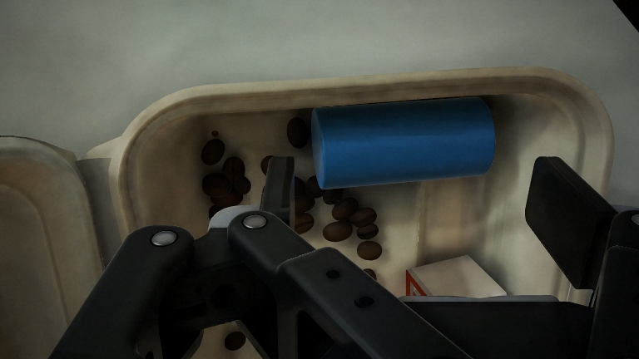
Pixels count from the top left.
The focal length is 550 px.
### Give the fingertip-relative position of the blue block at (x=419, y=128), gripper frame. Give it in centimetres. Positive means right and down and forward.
(0.6, -1.0, 1.6)

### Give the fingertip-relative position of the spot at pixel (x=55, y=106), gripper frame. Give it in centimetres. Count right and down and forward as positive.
(-11.8, -1.4, 2.8)

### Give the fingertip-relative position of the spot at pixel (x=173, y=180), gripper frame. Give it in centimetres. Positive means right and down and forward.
(-7.6, 0.6, 1.0)

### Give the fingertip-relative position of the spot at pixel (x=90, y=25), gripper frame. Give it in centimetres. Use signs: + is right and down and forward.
(-10.2, -4.1, 3.0)

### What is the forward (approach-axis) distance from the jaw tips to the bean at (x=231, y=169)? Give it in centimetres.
2.8

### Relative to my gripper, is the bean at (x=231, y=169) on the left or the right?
left

